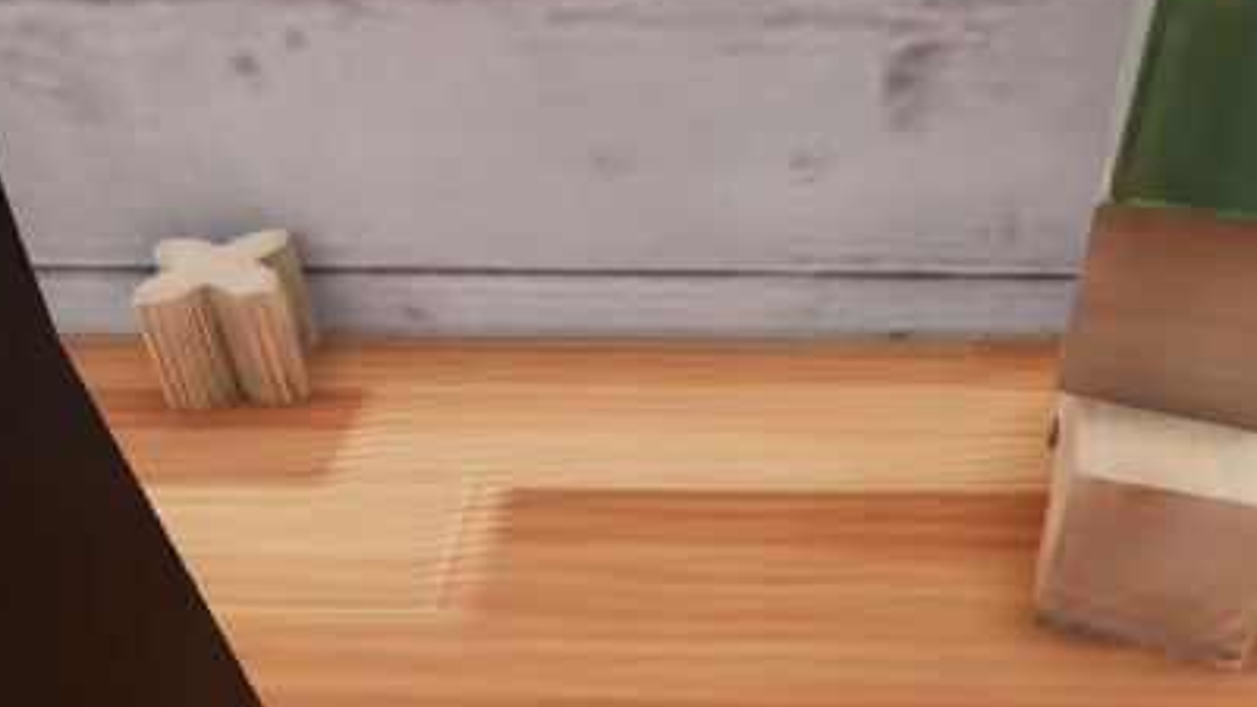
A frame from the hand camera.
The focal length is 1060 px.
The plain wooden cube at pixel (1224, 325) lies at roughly 5 in from the camera.
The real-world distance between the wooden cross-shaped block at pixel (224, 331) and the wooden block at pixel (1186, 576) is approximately 7 in.
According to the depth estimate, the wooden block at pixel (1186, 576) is 6 in from the camera.
